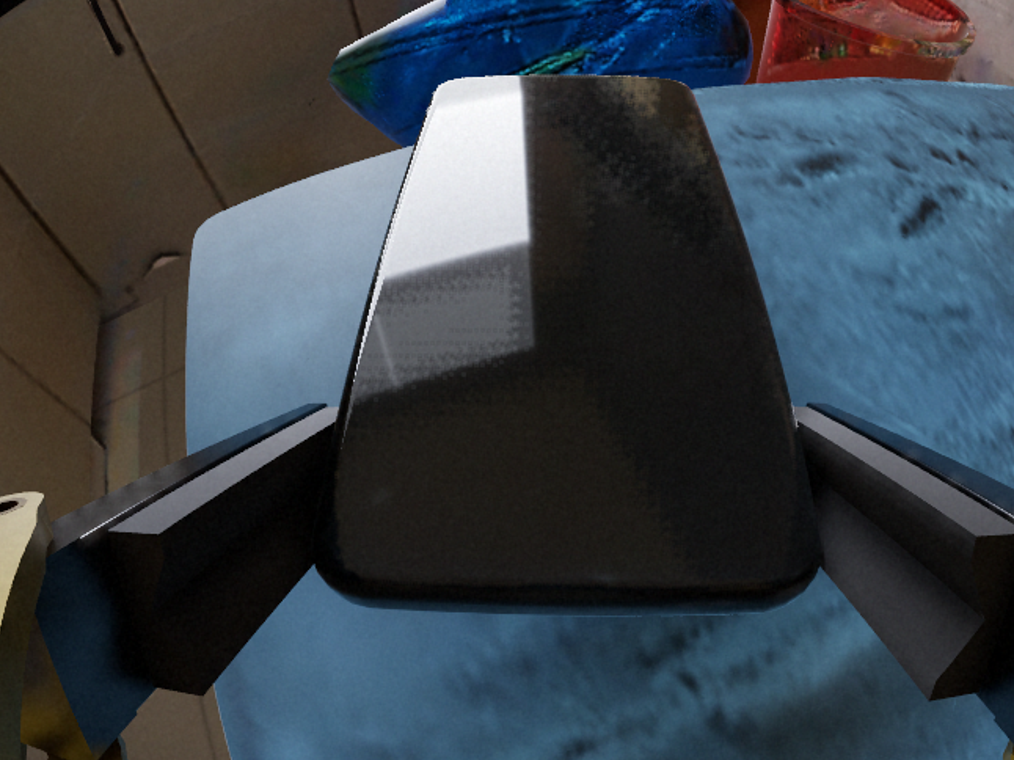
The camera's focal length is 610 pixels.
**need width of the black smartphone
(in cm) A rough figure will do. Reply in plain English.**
The width of the black smartphone is 8 cm.

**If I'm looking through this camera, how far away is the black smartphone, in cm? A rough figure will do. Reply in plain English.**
The black smartphone sits 10 cm from the camera.

